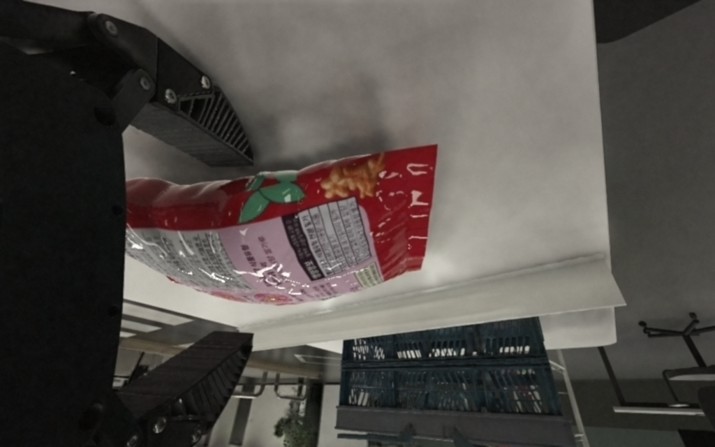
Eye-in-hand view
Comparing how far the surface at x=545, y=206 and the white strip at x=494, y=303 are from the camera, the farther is the white strip at x=494, y=303.
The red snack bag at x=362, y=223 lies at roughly 0.146m from the camera.
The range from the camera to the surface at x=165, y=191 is 0.160m.
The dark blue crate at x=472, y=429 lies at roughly 0.334m from the camera.
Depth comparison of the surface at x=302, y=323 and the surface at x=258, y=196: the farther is the surface at x=302, y=323.
